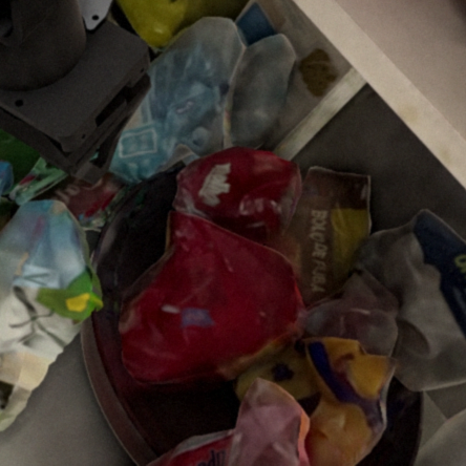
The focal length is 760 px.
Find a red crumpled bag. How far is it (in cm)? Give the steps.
Position in the image: (237, 319)
Edge pixels: (133, 283), (278, 347)
Apparent span = √((278 − 133)² + (347 − 283)²) = 158 px
Real span ≈ 12.3 cm
Distance = focal length × real span / apparent span = 760 × 12.3 / 158 = 59.2 cm
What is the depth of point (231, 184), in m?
0.593
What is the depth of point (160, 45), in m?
0.643
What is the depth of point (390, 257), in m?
0.658
